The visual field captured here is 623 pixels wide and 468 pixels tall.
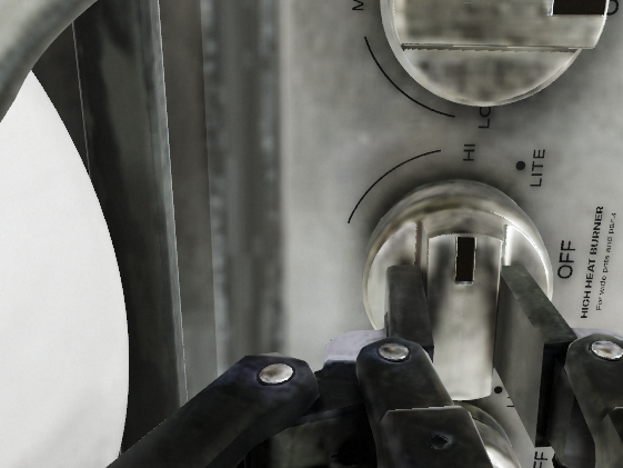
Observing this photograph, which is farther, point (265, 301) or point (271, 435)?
point (265, 301)

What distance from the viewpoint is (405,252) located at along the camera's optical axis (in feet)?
0.557

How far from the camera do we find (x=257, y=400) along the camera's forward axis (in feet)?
0.369

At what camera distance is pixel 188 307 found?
0.248 m

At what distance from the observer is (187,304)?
0.813ft

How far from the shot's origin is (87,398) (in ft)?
0.432

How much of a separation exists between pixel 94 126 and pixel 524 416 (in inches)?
4.08

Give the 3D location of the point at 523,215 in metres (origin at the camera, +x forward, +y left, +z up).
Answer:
(0.173, -0.048, 0.004)

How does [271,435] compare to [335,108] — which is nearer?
[271,435]

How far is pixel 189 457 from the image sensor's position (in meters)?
0.100

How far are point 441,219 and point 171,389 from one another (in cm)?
7.5

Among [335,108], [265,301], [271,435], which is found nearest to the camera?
[271,435]

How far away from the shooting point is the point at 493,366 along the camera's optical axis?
0.161 metres

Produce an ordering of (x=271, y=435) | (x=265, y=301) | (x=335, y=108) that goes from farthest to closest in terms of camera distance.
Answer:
(x=265, y=301)
(x=335, y=108)
(x=271, y=435)

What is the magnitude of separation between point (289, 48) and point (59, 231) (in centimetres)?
7.6

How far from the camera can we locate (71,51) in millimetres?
226

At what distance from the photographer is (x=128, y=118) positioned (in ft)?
0.530

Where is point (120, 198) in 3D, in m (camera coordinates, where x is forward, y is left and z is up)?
(0.168, 0.041, 0.008)

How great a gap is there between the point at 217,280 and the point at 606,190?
4.67 inches

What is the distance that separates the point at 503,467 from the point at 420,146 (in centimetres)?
8.1

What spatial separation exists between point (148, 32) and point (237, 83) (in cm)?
4.9

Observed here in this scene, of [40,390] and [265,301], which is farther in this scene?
[265,301]

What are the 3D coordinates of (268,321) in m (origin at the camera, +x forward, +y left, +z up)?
(0.208, 0.011, -0.023)
